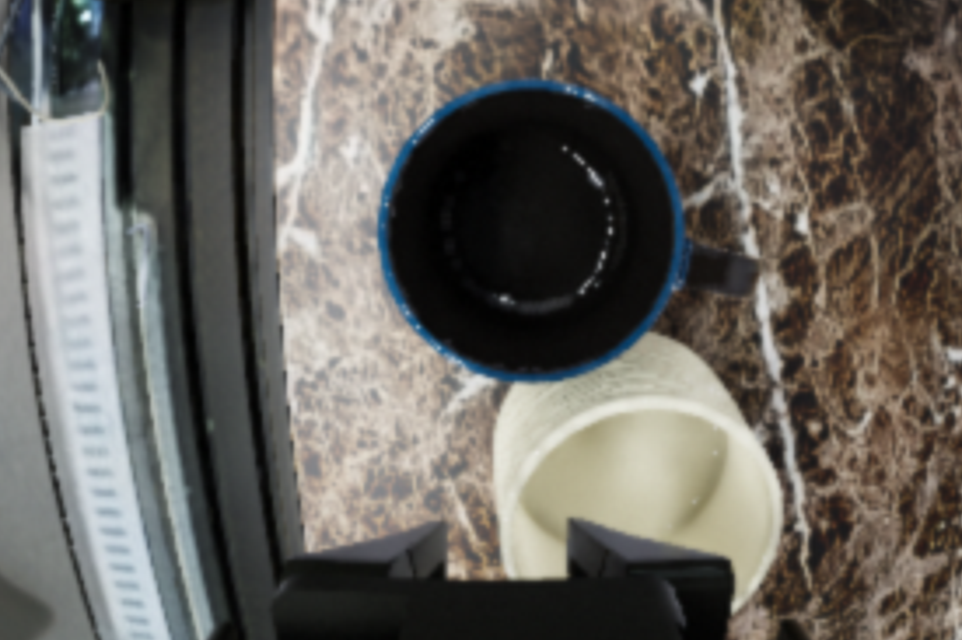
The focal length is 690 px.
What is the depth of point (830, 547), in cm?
30.0
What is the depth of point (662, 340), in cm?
26.2
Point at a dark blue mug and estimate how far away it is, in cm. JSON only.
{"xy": [578, 267], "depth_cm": 26.3}
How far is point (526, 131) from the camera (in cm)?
24.7
